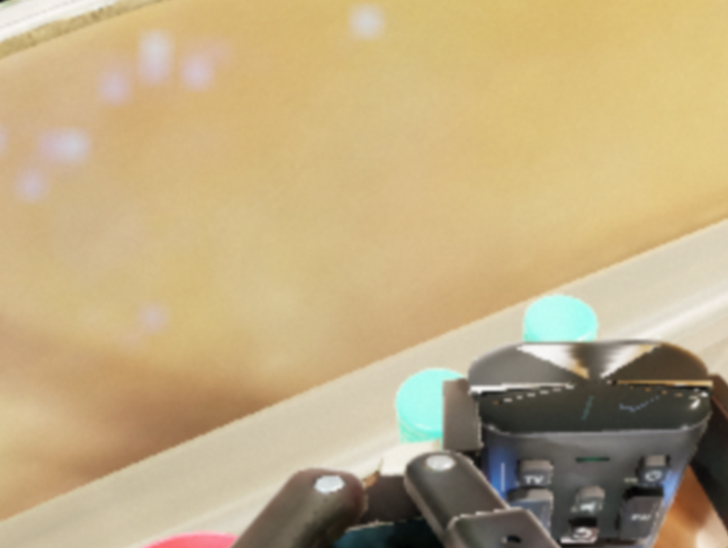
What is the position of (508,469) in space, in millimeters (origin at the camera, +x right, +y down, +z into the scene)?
(30, 42, 149)

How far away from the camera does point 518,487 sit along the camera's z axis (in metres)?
0.152

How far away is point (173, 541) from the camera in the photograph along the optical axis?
0.324 meters

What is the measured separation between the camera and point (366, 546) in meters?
0.112

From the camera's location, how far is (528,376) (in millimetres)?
147

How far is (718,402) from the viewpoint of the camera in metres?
0.137

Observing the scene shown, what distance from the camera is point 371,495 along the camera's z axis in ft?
0.398

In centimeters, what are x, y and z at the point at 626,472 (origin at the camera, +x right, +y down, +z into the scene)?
(5.6, 4.3, 14.6)

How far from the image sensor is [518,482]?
0.148 meters

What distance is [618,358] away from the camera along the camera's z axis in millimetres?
148

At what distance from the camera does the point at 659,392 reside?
0.141 metres
